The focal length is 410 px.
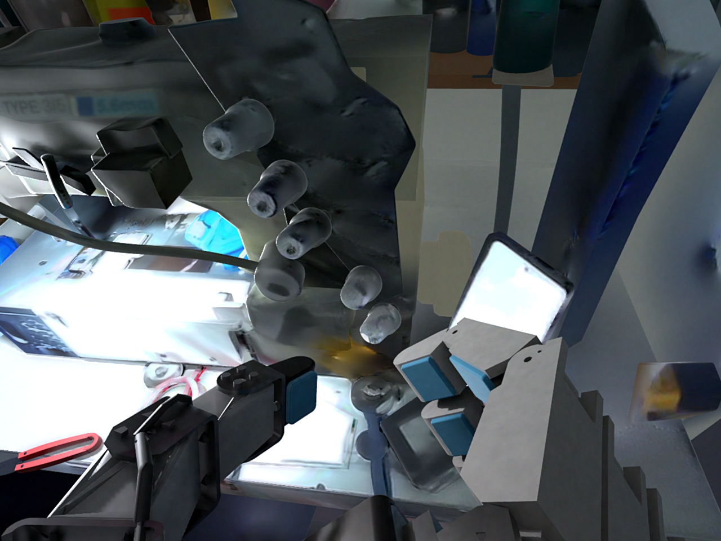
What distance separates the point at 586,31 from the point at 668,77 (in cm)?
40.6

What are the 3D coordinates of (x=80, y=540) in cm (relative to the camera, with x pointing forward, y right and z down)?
(10.6, -7.2, 6.9)

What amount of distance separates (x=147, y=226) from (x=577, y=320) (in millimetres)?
482

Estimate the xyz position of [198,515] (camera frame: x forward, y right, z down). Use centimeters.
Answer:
(14.9, -5.9, 8.9)

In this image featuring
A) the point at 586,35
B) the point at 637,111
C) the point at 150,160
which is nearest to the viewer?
the point at 150,160

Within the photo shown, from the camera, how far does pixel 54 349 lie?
0.463 metres

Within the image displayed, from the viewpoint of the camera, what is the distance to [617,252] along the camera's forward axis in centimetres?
36.1

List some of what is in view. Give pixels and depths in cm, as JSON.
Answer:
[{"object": "knob", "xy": [264, 196], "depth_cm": 21.7}, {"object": "thread snips", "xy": [69, 442], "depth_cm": 39.8}]

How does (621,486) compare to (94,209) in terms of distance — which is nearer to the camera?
(621,486)

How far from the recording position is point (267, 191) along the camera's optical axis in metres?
0.216

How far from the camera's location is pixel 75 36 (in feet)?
0.991

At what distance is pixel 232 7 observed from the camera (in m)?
0.475

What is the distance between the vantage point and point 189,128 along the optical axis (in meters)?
0.267

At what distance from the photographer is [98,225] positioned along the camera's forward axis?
49.0 cm

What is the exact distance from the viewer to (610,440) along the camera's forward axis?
0.130m

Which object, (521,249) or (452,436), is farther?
(521,249)

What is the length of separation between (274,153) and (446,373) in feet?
0.527

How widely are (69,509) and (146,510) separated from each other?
0.072 ft
